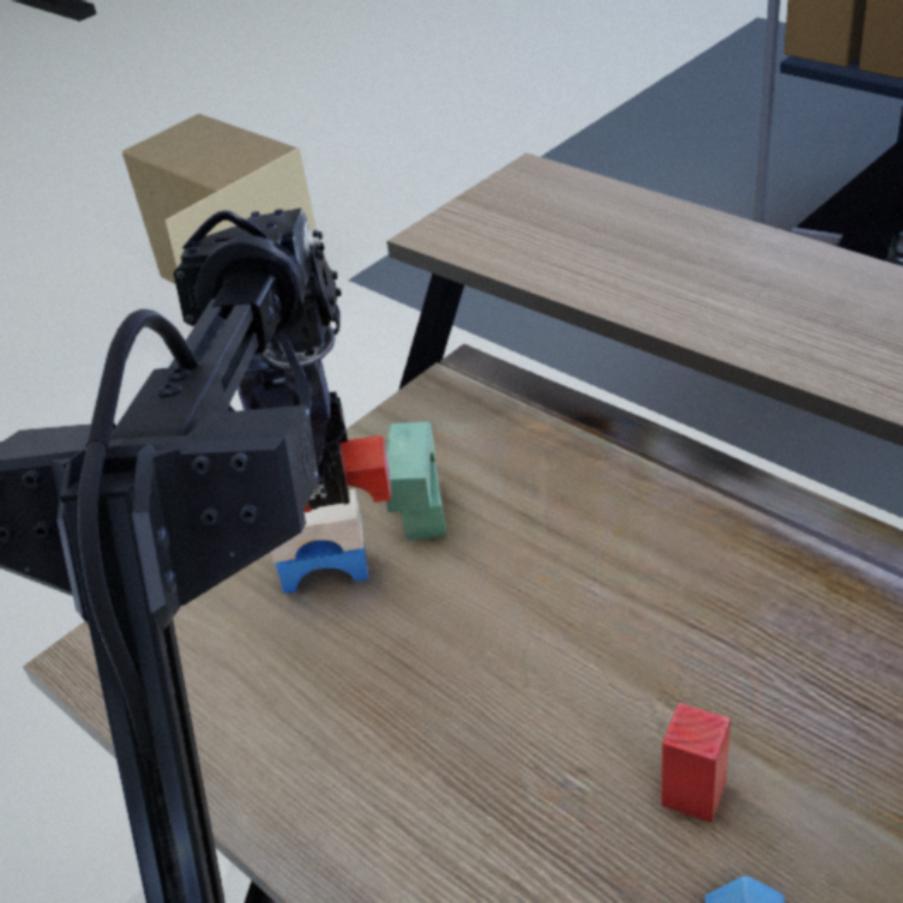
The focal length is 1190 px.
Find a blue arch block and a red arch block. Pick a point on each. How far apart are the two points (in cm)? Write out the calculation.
Blue arch block: at (337, 556), depth ≈ 79.6 cm
Red arch block: at (360, 466), depth ≈ 71.7 cm
Offset across the image ≈ 6.5 cm
Depth offset = 79.6 − 71.7 = 7.9 cm
Distance = √(offset across the image² + depth offset²) = √(6.5² + 7.9²) = 10.2 cm
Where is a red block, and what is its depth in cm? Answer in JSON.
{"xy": [696, 730], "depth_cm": 62.4}
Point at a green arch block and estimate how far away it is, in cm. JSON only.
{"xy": [407, 464], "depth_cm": 80.9}
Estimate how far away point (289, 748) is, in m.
0.715
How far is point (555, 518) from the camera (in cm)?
84.1
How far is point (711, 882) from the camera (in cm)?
62.1
